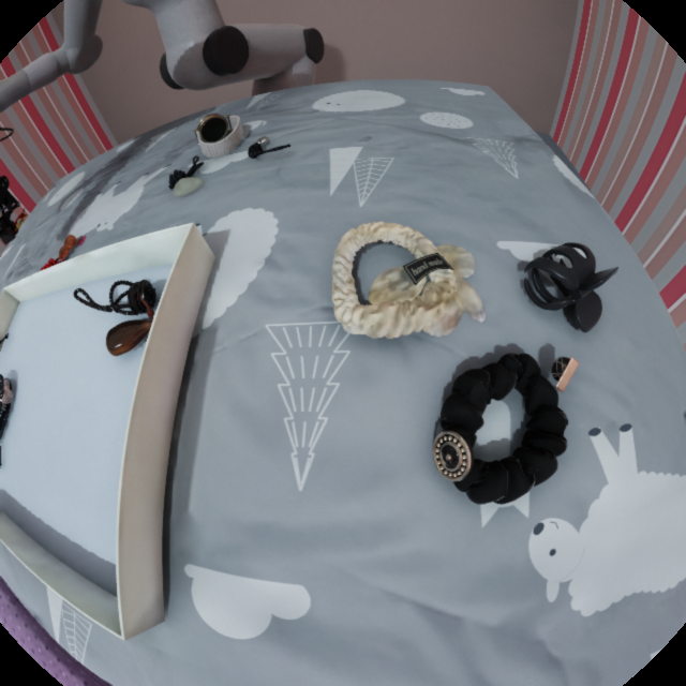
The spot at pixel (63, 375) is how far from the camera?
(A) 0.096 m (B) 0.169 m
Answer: (B) 0.169 m
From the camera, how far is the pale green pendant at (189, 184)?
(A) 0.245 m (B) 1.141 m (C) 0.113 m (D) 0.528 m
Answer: (A) 0.245 m
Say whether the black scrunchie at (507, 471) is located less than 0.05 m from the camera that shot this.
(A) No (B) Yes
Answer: (A) No
